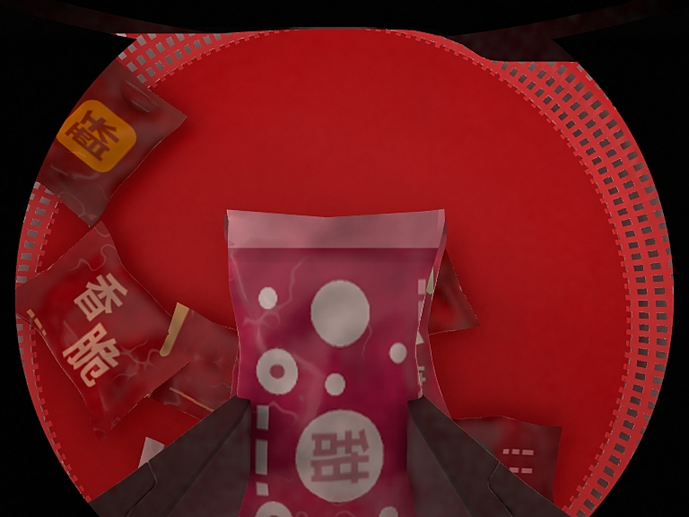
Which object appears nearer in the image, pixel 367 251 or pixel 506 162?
pixel 367 251

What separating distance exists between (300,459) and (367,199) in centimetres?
11.1

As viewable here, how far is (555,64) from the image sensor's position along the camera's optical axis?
19.6 centimetres

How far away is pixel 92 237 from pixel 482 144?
15.7 cm

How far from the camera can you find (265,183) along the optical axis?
19.4 cm

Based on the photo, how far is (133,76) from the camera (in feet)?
0.620

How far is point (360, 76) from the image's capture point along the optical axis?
0.202 m

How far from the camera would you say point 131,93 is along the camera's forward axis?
0.189 metres

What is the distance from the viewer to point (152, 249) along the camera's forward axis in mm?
189

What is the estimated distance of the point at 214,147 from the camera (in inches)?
7.75

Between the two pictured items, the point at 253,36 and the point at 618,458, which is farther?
the point at 253,36

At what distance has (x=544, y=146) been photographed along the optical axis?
197mm

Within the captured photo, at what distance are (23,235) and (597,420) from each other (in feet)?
0.757

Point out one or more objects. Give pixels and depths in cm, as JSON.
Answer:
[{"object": "red candy packet", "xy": [102, 303], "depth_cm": 17.1}]

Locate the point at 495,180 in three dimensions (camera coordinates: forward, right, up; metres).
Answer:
(0.194, 0.061, 0.032)

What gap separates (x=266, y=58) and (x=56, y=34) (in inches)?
8.11

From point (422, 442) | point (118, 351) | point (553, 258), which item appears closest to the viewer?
point (422, 442)

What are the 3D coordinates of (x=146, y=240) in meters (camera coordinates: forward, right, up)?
(0.190, -0.079, 0.007)
